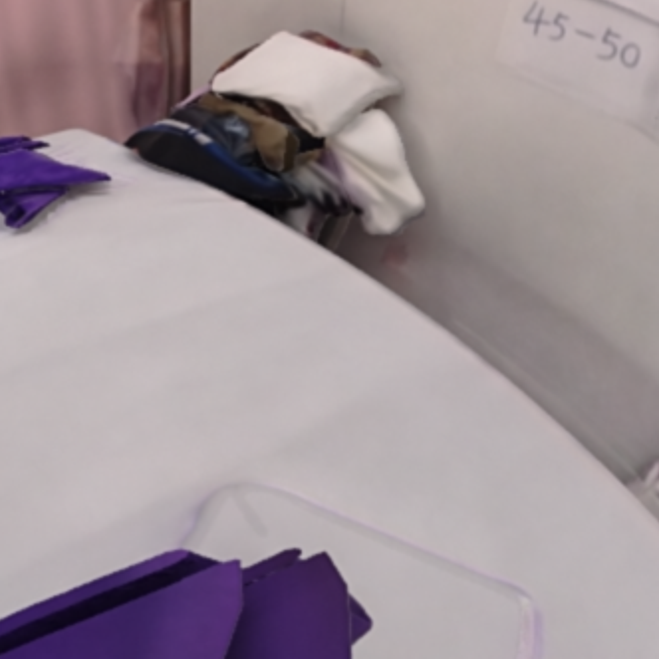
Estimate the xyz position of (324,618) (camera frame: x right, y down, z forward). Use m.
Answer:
(0.001, 0.042, 0.074)

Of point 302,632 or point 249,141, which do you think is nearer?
point 302,632

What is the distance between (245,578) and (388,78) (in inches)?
40.29

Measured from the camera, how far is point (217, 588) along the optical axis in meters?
0.064

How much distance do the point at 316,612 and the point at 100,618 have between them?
0.108ft

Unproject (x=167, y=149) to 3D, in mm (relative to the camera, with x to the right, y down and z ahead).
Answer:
(-253, -321, 896)

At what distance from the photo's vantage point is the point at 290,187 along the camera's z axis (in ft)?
2.995

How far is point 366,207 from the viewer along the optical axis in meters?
0.947

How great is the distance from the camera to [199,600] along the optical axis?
0.062 meters

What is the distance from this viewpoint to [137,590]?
88 mm

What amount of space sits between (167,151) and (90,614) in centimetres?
91.6

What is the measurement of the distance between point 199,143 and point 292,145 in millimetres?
155

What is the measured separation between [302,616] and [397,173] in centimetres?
95.1

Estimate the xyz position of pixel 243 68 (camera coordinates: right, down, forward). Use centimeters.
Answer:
(-12.1, -48.9, 94.4)

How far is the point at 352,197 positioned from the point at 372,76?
0.238m

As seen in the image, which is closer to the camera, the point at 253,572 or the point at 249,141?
the point at 253,572

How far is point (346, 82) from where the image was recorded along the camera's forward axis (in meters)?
0.919

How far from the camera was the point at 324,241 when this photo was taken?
1056 mm

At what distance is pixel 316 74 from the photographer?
0.910 metres

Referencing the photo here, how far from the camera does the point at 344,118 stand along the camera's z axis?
36.08 inches
